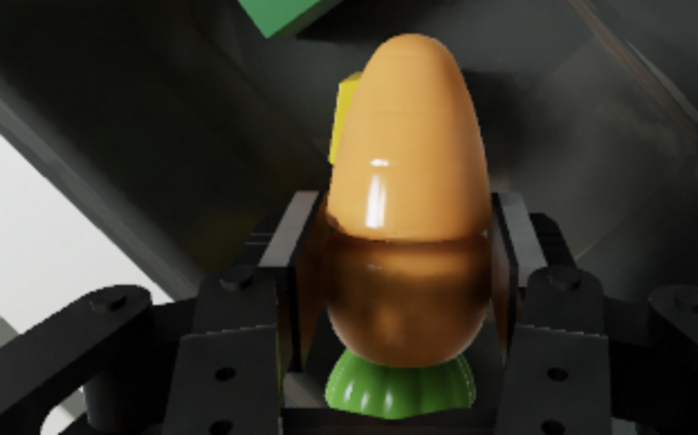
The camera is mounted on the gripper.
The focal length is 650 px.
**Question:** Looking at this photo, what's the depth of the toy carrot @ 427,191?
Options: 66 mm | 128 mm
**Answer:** 128 mm

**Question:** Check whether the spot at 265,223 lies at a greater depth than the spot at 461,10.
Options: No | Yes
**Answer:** No

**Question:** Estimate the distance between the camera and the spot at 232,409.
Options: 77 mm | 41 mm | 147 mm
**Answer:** 77 mm

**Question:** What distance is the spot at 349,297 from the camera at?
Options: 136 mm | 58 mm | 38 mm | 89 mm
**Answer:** 136 mm

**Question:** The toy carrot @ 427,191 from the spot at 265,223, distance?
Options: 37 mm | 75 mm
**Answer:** 37 mm

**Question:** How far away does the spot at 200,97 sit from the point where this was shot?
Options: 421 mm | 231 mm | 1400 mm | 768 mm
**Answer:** 231 mm

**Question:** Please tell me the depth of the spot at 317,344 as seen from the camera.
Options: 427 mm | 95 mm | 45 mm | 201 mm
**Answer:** 201 mm

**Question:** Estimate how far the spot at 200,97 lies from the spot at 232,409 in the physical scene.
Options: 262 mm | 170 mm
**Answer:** 170 mm

